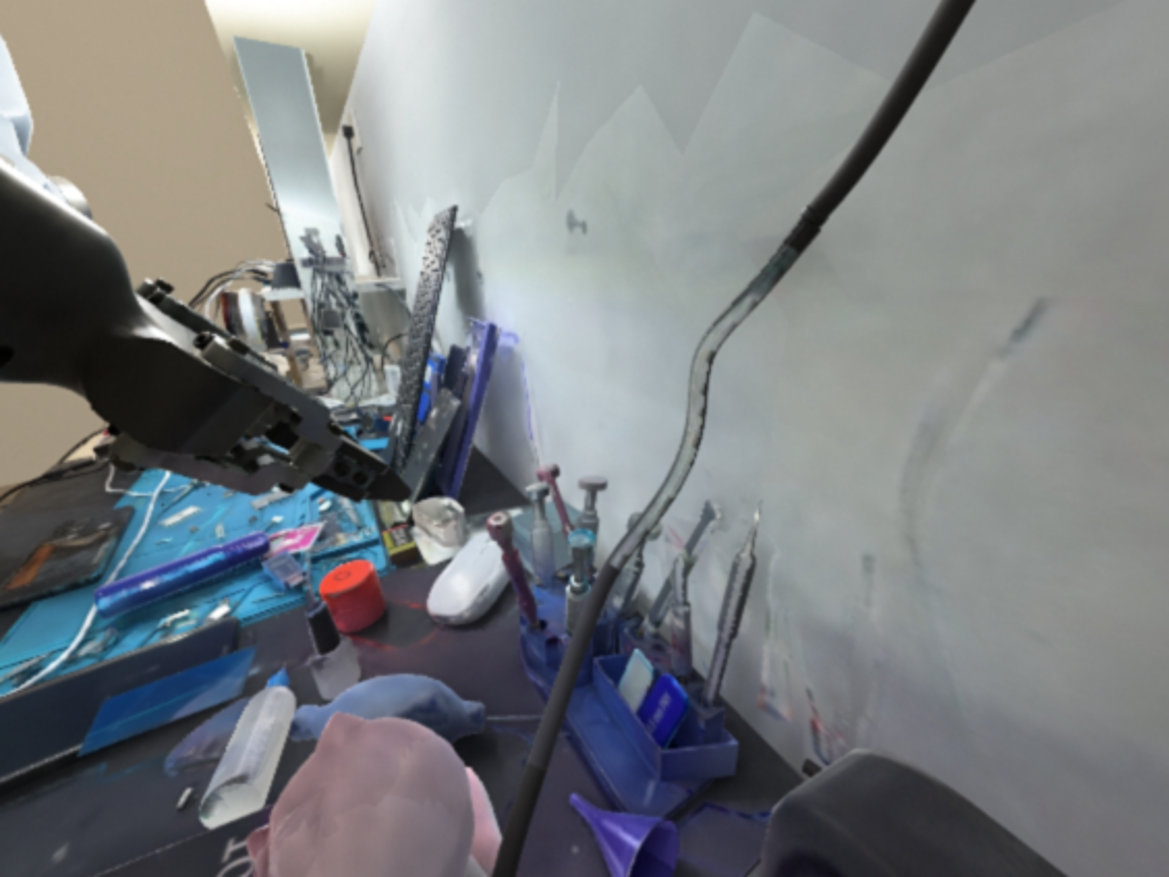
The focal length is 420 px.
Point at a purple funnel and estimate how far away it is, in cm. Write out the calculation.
Pixel: (629, 842)
Opposite edges: (605, 858), (675, 823)
Apparent size = √((675 - 605)² + (858 - 823)²) = 78 px
Physical size ≈ 3.7 cm
Depth = focal length · physical size / apparent size = 420 · 3.7 / 78 = 19.9 cm
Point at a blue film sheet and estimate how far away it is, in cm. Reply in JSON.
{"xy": [133, 708], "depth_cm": 28.4}
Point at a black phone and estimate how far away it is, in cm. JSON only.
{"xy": [42, 734], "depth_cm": 27.4}
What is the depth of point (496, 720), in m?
0.264
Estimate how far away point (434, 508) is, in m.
0.481
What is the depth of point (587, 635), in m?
0.181
